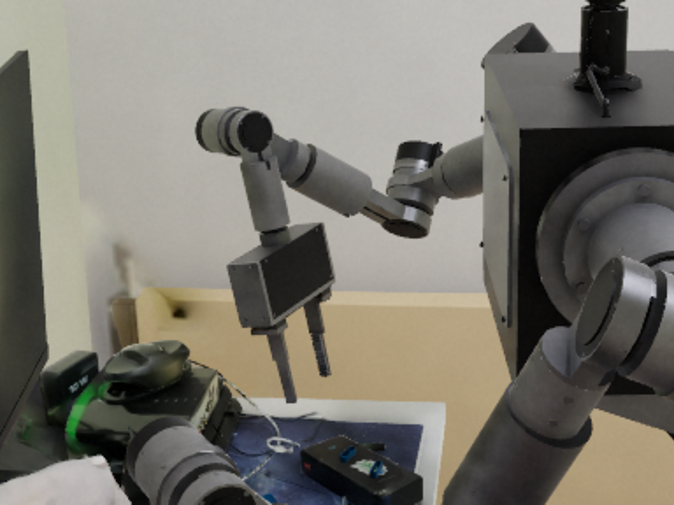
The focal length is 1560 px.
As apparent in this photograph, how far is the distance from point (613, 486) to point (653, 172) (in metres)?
1.497

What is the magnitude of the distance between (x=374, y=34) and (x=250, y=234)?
396mm

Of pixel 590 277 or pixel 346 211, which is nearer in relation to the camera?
pixel 590 277

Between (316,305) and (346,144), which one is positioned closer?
(316,305)

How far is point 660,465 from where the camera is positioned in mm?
2570

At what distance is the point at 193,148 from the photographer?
2548 millimetres

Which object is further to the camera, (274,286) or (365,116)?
(365,116)

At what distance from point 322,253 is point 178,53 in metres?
0.727

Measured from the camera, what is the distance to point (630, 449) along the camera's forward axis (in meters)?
2.567

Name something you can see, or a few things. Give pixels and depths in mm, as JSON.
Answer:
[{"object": "black power bank", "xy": [313, 462], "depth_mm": 1911}, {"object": "glossy oval gadget", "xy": [144, 362], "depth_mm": 1930}]

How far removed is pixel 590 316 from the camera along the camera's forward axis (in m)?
1.017

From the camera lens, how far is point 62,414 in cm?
194.8

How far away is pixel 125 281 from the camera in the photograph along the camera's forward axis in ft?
8.658

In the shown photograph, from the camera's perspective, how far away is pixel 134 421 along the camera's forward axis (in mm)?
1860

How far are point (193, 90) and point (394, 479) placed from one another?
35.47 inches

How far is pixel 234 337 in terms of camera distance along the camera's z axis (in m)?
2.594

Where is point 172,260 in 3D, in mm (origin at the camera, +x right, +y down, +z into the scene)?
(-275, 13, 2617)

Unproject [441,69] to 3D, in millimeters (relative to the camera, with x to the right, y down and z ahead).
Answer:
(165, -289, 2458)
